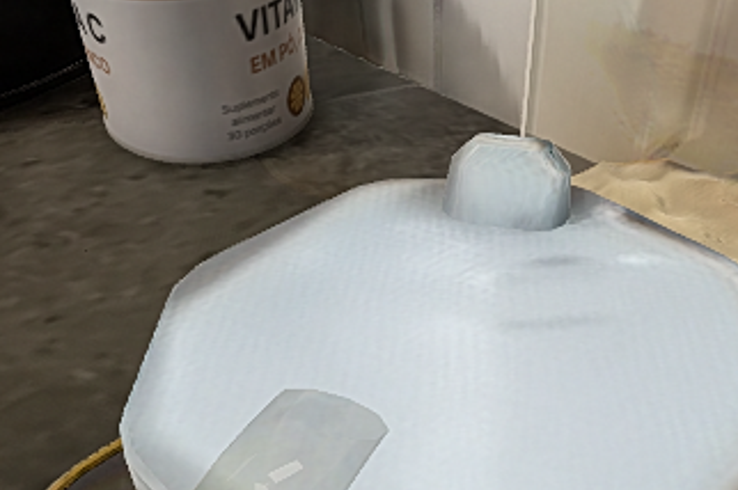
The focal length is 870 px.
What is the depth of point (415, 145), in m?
0.372
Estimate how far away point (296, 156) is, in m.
0.366
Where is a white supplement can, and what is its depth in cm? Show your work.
Location: (228, 40)
Opposite edges: (80, 35), (302, 10)
Apparent size = sqrt((302 - 80)**2 + (35 - 10)**2) = 223 px
Actual size ~ 8.8 cm
Depth = focal length * actual size / apparent size = 870 * 8.8 / 223 = 34.3 cm
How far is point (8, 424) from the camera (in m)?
0.252
